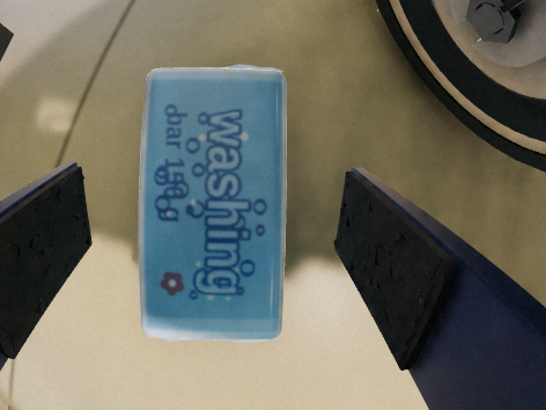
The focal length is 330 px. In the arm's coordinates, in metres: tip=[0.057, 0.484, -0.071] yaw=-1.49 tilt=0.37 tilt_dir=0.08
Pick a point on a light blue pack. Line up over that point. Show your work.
Light blue pack: at (213, 133)
Where the gripper would land: (213, 208)
Error right in the picture ≈ 0.000 m
Error up in the picture ≈ 0.024 m
Picture right, in the arm's axes = (cos(yaw), sin(yaw)) = (cos(-1.49), sin(-1.49)) = (0.081, -0.997)
Picture up, in the arm's axes = (-sin(yaw), cos(yaw)) = (0.997, 0.081)
Move = error right × picture right + error up × picture up = 0.000 × (0.081, -0.997) + 0.024 × (0.997, 0.081) = (0.024, 0.002) m
Goal = tip + move = (0.057, 0.484) + (0.024, 0.002) = (0.081, 0.486) m
Length of the move = √(0.024² + 0.002²) = 0.024 m
Lined up to begin with (within 0.02 m)? 0.024 ≥ 0.02, so no
